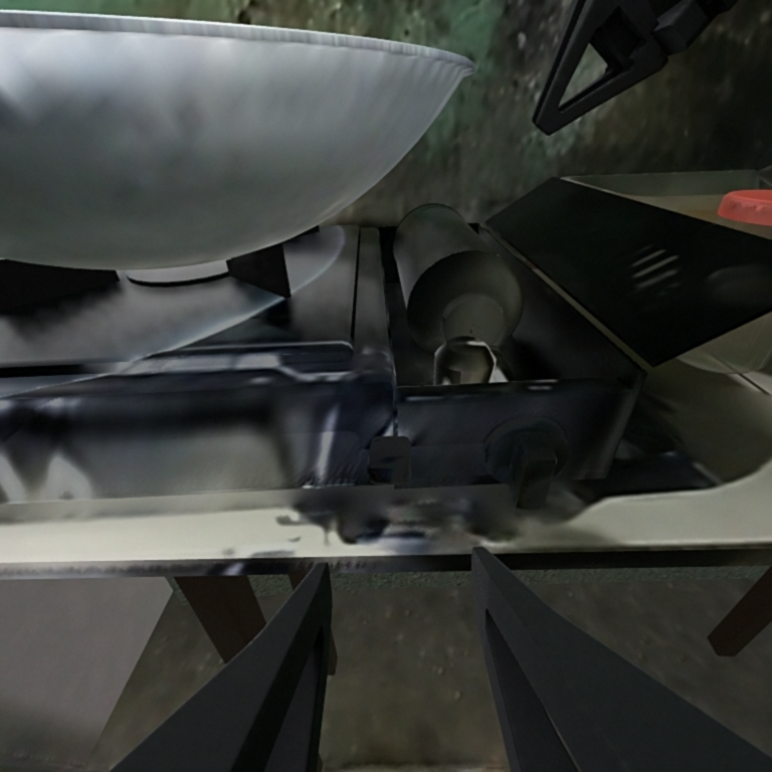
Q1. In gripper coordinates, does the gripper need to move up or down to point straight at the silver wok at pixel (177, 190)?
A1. up

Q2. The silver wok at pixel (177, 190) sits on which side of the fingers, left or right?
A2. left

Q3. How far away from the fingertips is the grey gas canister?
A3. 13.8 centimeters

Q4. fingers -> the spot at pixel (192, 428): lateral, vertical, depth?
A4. left by 7.5 centimeters, up by 2.0 centimeters and forward by 5.0 centimeters

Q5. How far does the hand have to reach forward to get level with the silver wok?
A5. 5.0 centimeters

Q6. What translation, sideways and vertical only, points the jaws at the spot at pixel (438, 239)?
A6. right by 3.0 centimeters and up by 8.8 centimeters

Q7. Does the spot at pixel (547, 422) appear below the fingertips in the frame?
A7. no

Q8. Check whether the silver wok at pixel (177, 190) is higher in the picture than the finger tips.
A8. yes

